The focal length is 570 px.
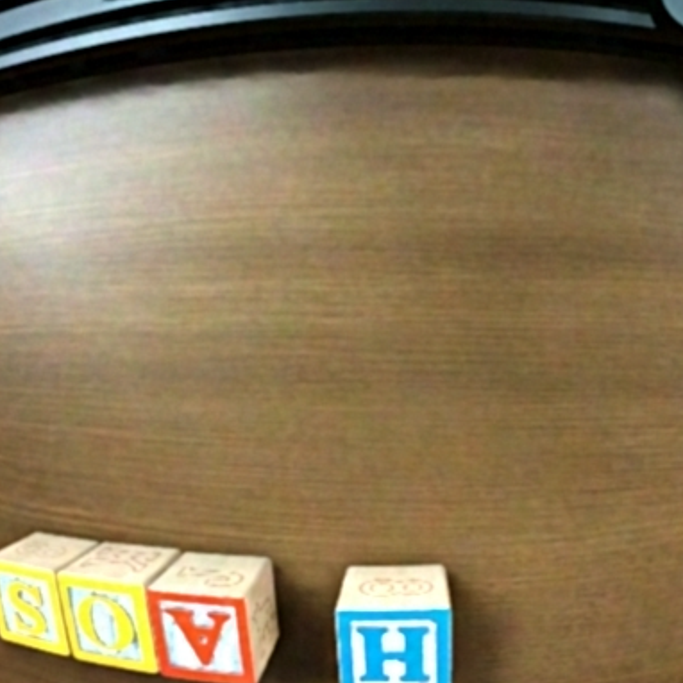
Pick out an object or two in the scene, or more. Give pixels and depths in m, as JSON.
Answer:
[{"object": "wooden block", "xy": [124, 615], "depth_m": 0.144}]

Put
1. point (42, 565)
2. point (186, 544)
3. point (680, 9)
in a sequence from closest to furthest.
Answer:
point (680, 9), point (42, 565), point (186, 544)

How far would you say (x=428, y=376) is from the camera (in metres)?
0.164

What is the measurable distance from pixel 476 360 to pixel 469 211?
4.4 centimetres

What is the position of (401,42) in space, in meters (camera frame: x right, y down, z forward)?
(0.017, -0.094, 0.162)

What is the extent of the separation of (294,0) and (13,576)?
0.198 m

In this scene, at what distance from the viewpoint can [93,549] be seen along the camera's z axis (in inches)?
6.61

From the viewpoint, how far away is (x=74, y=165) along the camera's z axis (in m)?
0.178

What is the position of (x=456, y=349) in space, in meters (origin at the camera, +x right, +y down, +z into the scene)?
(0.033, 0.002, 0.163)

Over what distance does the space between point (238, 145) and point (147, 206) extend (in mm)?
35

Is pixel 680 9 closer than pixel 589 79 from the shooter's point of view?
Yes

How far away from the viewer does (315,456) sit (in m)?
0.168

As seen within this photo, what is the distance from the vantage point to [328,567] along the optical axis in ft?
0.548

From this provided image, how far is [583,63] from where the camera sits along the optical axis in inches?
6.20

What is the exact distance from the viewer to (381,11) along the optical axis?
0.146 m

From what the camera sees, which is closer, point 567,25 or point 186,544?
point 567,25

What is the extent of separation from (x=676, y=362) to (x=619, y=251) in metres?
0.039

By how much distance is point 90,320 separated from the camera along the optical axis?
17.6 centimetres
